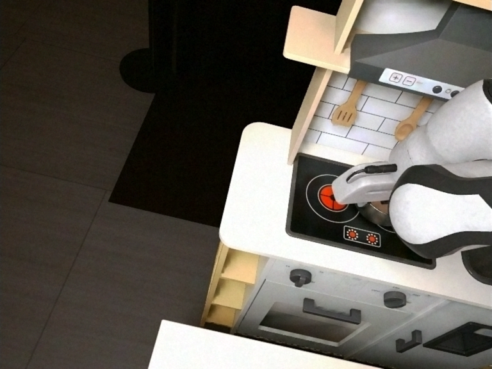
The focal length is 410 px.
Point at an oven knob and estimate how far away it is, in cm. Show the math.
Pixel: (395, 298)
Endpoints: (383, 299), (405, 299)
Apparent size = 405 - 383 = 22 px
Real size ≈ 3.8 cm
Distance = focal length × real size / apparent size = 410 × 3.8 / 22 = 70.8 cm
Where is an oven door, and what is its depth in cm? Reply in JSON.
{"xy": [327, 323], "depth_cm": 96.0}
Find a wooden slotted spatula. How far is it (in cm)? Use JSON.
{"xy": [357, 88], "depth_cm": 69.4}
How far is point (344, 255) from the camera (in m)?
0.709
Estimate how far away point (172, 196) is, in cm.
135.5
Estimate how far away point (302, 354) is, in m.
0.715
